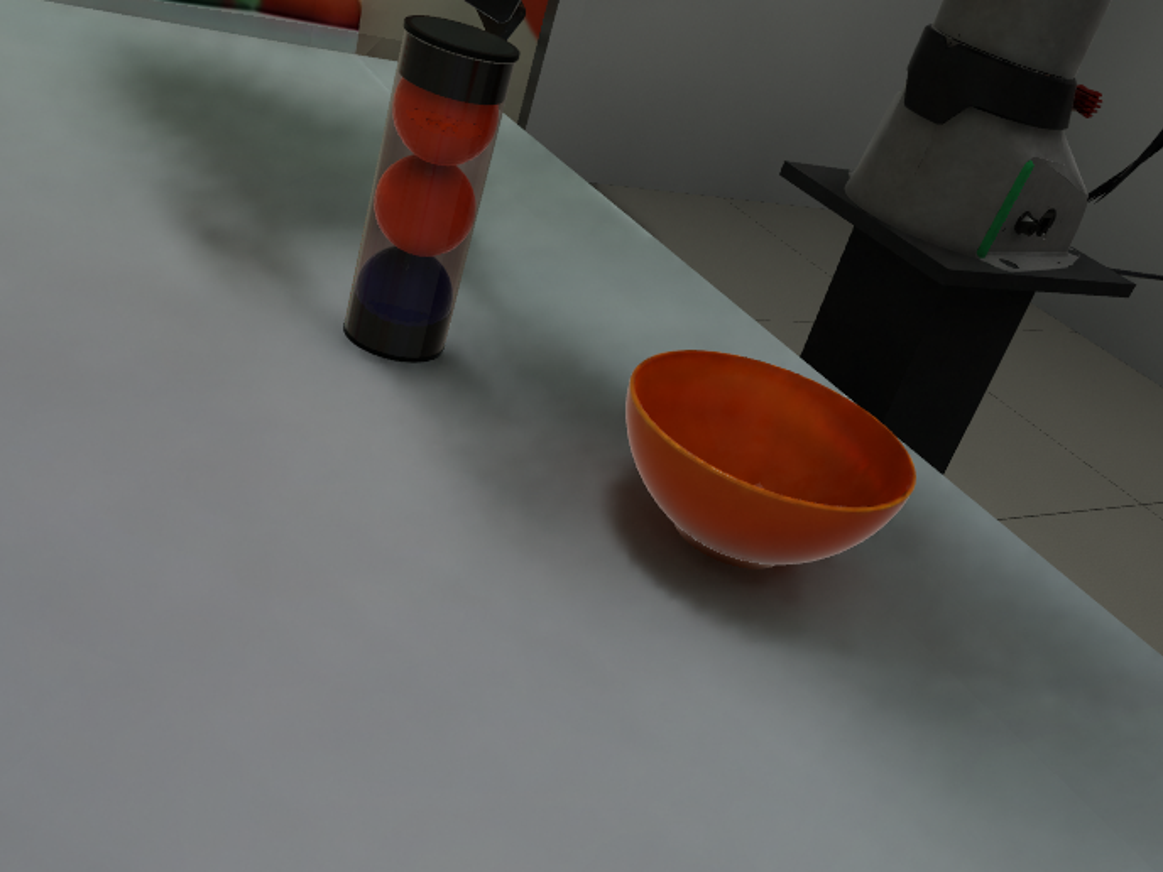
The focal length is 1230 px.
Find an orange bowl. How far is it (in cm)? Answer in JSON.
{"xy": [795, 441], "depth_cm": 52.1}
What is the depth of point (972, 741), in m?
0.426
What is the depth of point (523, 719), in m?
0.367
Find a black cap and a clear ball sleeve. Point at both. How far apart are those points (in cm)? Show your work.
Black cap: pixel (496, 51), depth ≈ 48.1 cm
Clear ball sleeve: pixel (420, 223), depth ≈ 50.4 cm
Offset across the image ≈ 7.1 cm
Depth offset = 50.4 − 48.1 = 2.3 cm
Distance = √(offset across the image² + depth offset²) = √(7.1² + 2.3²) = 7.5 cm
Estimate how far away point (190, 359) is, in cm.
48.6
